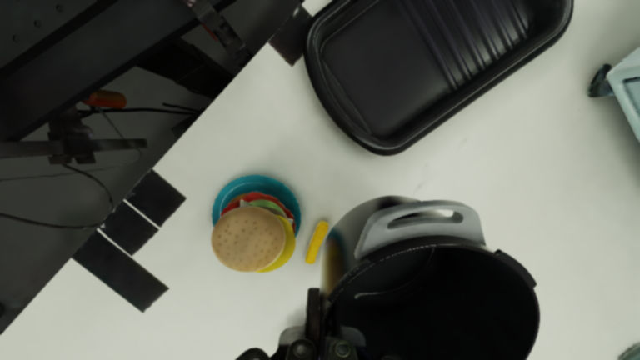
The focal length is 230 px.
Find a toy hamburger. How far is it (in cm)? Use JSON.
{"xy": [255, 242], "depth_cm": 20.8}
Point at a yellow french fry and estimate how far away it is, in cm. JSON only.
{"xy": [311, 251], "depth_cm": 27.5}
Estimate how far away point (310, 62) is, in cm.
21.9
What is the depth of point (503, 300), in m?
0.138
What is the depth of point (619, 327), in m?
0.327
